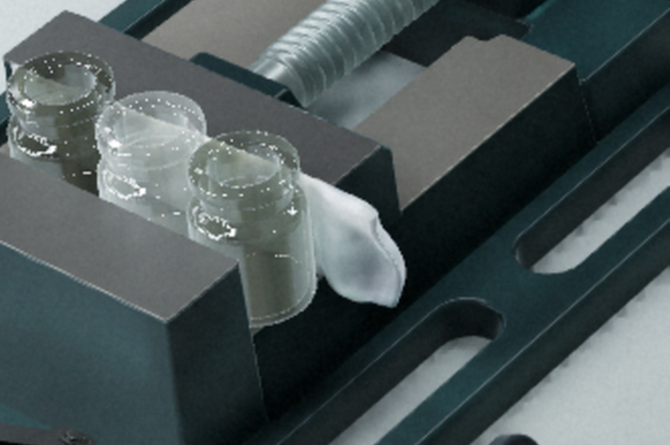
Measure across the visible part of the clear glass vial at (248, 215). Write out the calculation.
Physical span ≈ 3.5 cm
Endpoints: (239, 131), (260, 325)
Apparent span = √((260 − 239)² + (325 − 131)²) = 195 px
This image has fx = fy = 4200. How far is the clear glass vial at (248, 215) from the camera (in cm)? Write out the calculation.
Distance = focal length × physical span ÷ apparent span = 4200 × 3.5 ÷ 195 = 75.4 cm
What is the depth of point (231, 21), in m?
0.821
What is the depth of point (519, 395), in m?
0.760
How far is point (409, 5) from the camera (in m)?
0.805
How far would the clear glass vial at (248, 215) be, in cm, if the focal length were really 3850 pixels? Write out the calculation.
Distance = focal length × physical span ÷ apparent span = 3850 × 3.5 ÷ 195 = 69.1 cm
